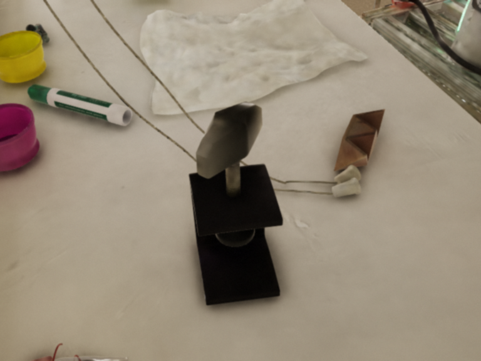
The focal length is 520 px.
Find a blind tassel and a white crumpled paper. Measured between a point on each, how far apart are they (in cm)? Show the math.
Blind tassel: at (345, 188), depth: about 37.9 cm
White crumpled paper: at (271, 38), depth: about 54.8 cm
Offset in the image plane: about 15.9 cm
Depth offset = 54.8 - 37.9 = 16.9 cm
Straight-line distance = sqrt(offset in the image plane^2 + depth offset^2) = sqrt(15.9^2 + 16.9^2) = 23.2 cm
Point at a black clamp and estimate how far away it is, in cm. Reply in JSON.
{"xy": [227, 250], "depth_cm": 35.1}
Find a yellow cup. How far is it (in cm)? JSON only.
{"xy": [22, 66], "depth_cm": 53.8}
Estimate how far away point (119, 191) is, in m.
0.416
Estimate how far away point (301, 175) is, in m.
0.406
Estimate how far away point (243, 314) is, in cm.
32.1
